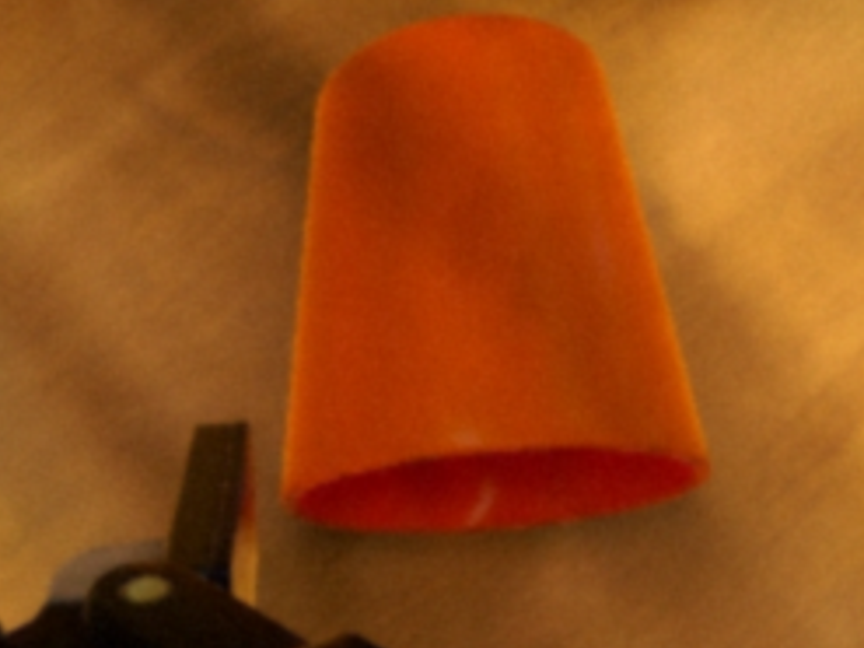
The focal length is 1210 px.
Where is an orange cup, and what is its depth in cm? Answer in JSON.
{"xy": [526, 253], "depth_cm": 19.7}
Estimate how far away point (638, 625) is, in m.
0.260
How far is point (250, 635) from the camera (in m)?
0.103
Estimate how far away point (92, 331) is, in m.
0.265
